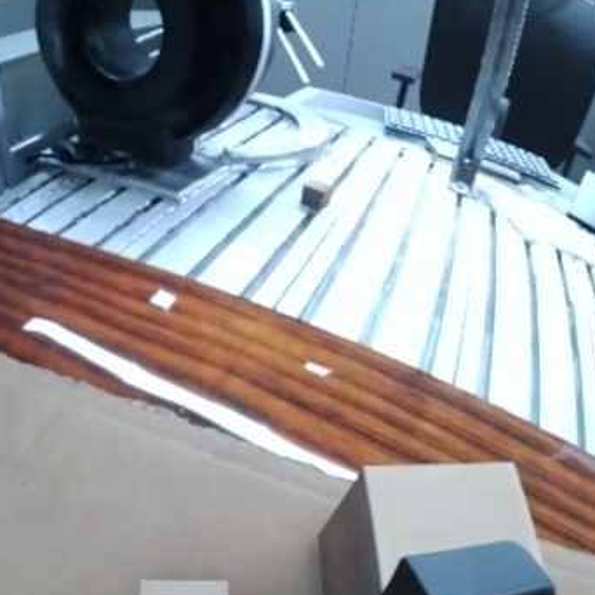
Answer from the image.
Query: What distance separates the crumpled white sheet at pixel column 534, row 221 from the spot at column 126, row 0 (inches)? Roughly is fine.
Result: 19
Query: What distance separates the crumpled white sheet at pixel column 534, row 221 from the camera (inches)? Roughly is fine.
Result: 19
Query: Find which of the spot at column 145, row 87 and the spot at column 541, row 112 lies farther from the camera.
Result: spot at column 541, row 112
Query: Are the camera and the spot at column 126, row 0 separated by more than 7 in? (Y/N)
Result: Y
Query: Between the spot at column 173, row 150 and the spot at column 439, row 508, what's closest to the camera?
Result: spot at column 439, row 508
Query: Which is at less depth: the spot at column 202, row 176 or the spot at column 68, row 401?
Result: spot at column 68, row 401
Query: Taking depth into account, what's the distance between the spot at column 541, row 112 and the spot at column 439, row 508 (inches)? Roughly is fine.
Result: 51
